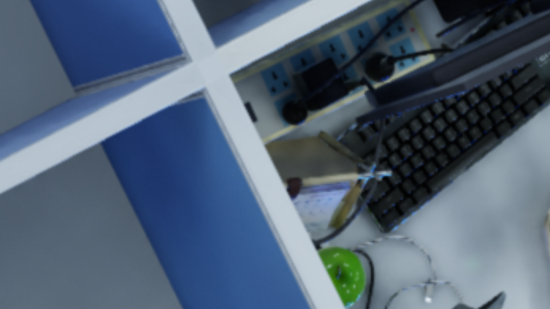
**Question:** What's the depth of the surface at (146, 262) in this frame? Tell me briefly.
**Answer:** I'd say 15 feet.

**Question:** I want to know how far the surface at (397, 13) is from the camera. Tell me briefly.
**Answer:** I'd say 15 feet.

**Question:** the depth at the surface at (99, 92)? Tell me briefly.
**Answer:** Approximately 14 feet.

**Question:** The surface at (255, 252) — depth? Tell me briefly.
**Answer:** Its depth is about 14 feet.

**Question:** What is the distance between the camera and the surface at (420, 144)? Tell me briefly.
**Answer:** I'd estimate 15 feet.

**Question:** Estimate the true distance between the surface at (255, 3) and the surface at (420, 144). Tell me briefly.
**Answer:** approx 1 foot

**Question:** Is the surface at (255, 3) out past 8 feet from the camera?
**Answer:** yes

